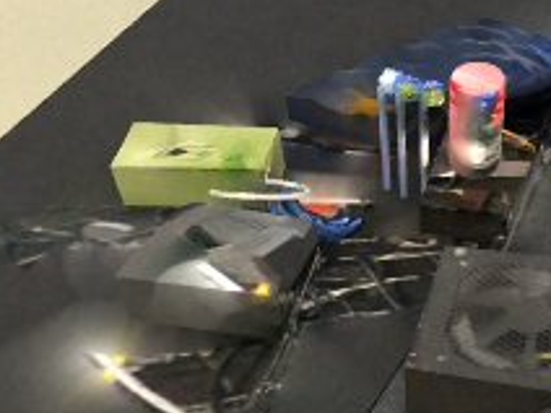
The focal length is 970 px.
**what is distance of the spot at pixel 526,388 to the camera
Round it.**
The depth is 77 cm.

**Looking at this photo, is the spot at pixel 318,94 or the black power supply at pixel 534,320 farther from where the picture was taken?**
The spot at pixel 318,94 is farther.

**What depth would a depth sensor at the camera report for the slender sticks at pixel 435,92? Round it.**
I'd say 92 cm.

**What's the camera's distance to the spot at pixel 534,84? Round it.**
111 cm or so.

**Would the spot at pixel 495,224 be more than 43 cm from the camera in this shot? True or false?**
true

**Estimate the camera's range to the spot at pixel 146,188. Round it.**
Roughly 107 cm from the viewpoint.

